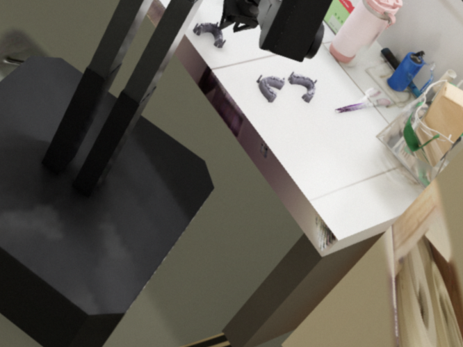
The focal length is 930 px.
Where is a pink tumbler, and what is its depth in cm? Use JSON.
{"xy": [361, 33], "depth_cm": 237.1}
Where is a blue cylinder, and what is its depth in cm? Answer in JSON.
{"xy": [400, 73], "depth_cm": 242.4}
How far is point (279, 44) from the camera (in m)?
1.823
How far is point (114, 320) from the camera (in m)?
2.059
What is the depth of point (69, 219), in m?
2.172
